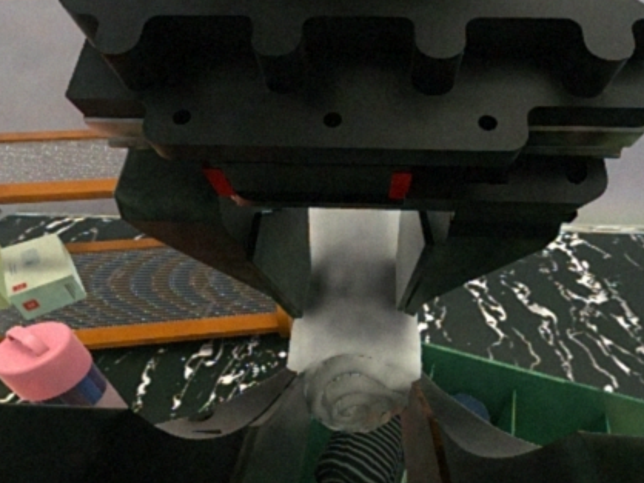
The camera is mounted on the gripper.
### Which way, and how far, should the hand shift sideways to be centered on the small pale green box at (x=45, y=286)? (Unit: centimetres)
32.7 cm to the left

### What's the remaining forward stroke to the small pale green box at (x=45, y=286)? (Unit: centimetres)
16.3 cm

